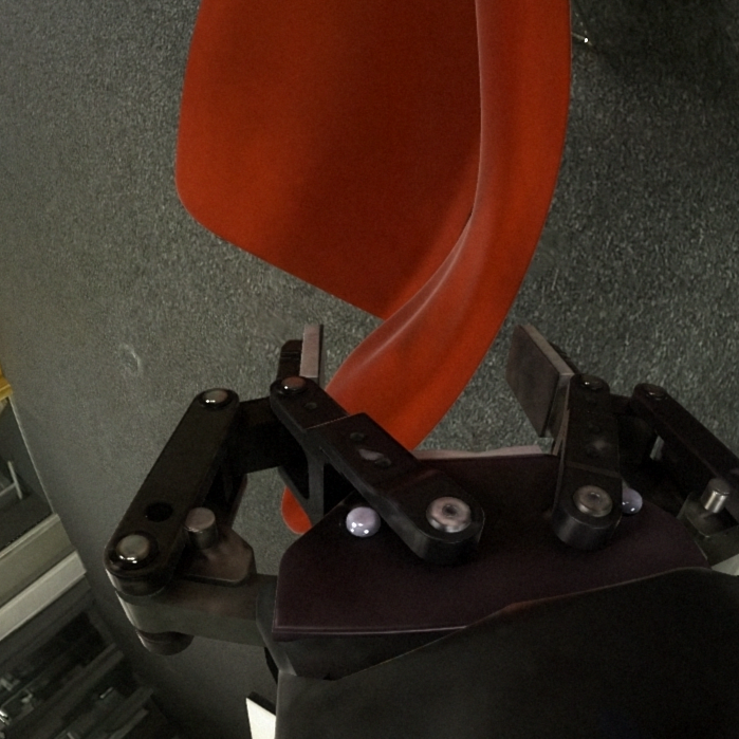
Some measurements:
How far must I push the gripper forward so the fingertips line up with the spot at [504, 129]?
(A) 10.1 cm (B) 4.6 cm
B
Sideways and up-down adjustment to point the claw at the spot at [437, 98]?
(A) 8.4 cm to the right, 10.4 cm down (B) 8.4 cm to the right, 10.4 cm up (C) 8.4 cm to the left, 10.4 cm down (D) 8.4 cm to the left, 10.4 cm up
B
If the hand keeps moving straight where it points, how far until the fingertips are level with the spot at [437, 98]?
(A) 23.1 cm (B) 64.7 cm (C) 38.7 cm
C
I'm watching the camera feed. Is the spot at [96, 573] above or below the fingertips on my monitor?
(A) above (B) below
B
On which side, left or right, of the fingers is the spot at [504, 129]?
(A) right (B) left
A
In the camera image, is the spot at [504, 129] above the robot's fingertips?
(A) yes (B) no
A
